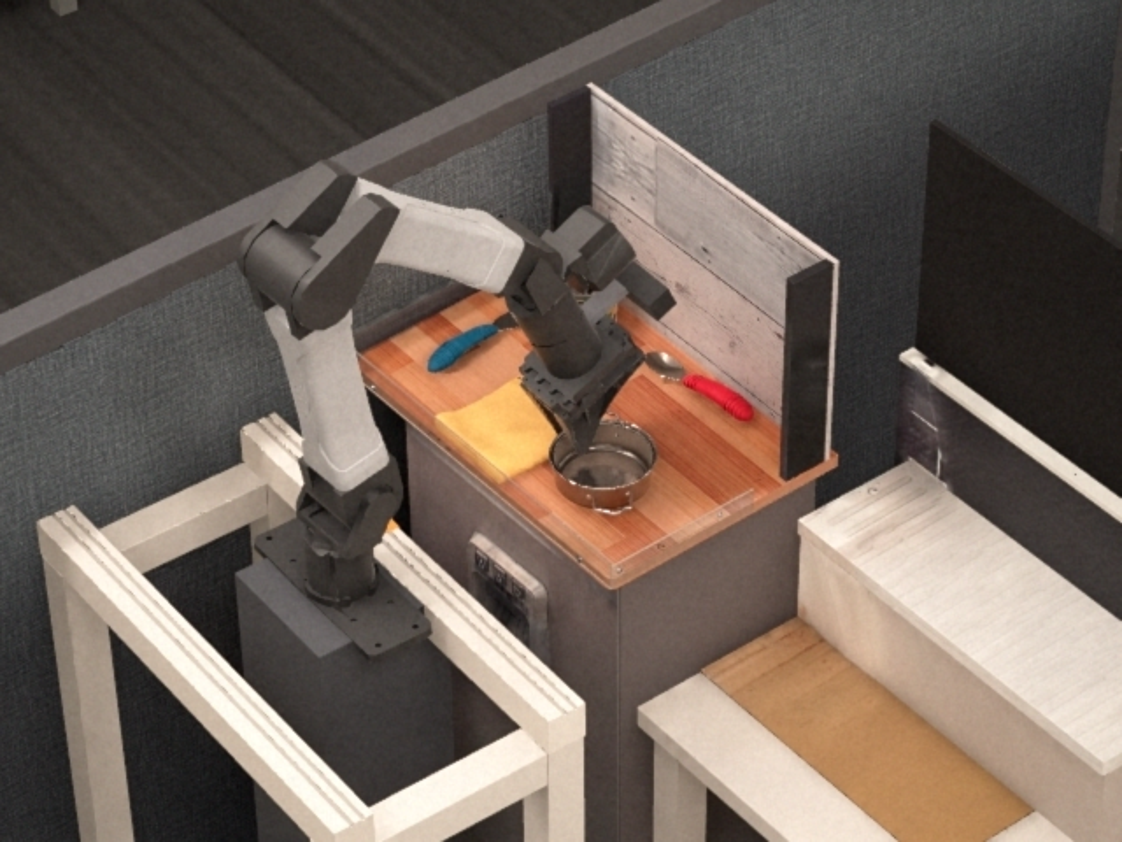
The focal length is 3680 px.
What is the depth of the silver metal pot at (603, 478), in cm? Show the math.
Physical size ≈ 10.2 cm
Opposite edges: (557, 435), (646, 490)
Size in the image = sqrt((646 - 557)^2 + (490 - 435)^2) = 105 px
Distance from the camera = focal length * physical size / size in the image = 3680 * 10.2 / 105 = 357.5 cm
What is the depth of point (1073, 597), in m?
3.406
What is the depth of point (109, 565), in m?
3.370
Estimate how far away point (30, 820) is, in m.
3.641
